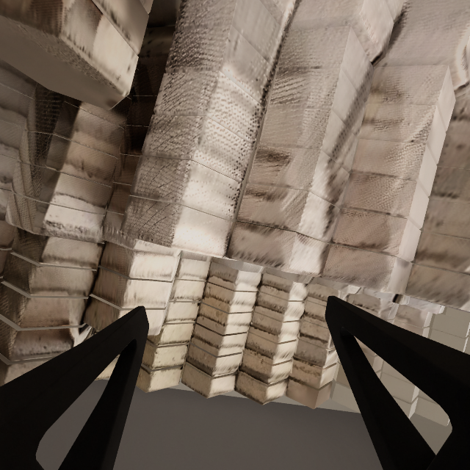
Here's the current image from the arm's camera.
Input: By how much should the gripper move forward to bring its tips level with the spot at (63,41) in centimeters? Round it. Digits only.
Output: 28
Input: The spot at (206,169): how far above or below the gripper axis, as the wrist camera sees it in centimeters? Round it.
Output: up 3
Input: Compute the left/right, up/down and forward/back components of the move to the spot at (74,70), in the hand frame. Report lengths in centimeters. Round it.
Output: left 23 / up 17 / forward 34
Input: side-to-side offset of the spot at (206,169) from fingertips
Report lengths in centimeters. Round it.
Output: left 4
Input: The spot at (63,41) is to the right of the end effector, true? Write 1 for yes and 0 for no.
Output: 0
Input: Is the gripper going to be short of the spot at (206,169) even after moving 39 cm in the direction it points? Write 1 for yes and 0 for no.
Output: 0
